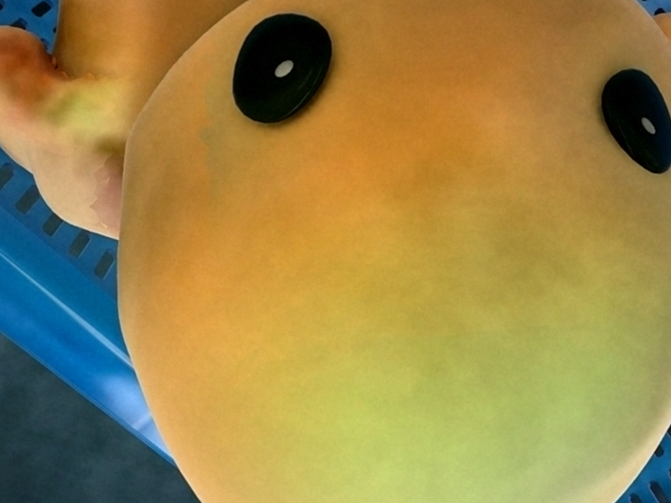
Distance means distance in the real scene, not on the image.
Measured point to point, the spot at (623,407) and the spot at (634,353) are 0.7 cm apart.
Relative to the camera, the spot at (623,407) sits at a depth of 10.9 cm.
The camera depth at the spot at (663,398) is 11.5 cm.
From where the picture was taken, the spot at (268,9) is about 12.2 cm away.
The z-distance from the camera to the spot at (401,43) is 11.4 cm.
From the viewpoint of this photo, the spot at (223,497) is 11.9 cm away.
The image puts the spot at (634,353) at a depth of 10.8 cm.
